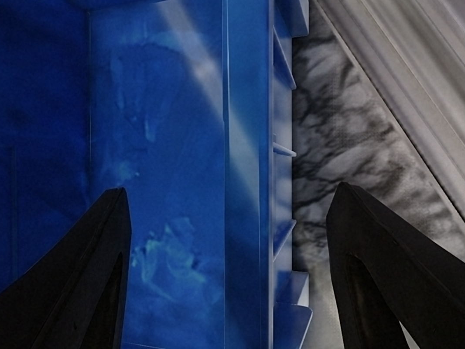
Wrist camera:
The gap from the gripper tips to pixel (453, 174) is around 0.175 m.
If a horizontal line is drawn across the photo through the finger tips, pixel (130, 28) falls above it.
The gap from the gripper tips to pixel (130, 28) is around 0.177 m.
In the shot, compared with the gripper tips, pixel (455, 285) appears lower.
